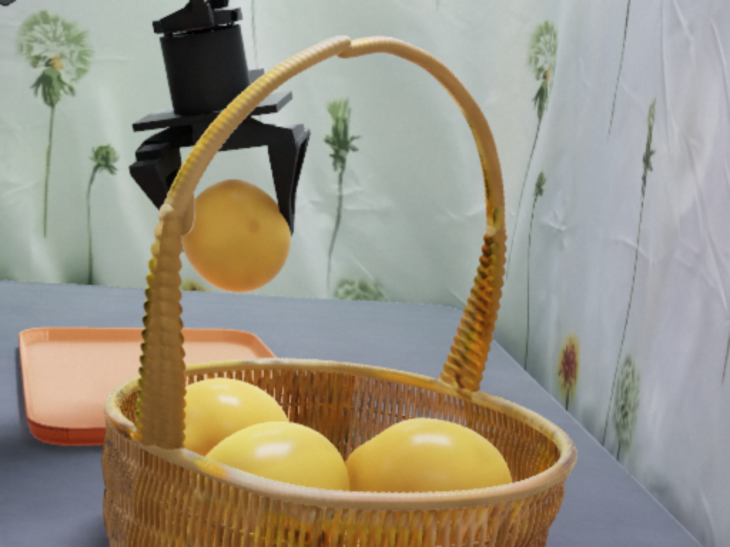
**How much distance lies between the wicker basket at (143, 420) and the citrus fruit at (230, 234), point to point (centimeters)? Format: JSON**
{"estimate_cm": 27.3}

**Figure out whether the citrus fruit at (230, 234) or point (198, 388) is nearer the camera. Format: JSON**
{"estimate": "point (198, 388)"}

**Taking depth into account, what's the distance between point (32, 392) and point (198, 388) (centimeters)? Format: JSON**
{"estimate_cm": 29.4}

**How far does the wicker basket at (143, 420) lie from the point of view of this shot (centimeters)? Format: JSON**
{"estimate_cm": 55.4}

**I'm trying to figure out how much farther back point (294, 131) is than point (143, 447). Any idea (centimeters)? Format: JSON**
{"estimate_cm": 24.7}

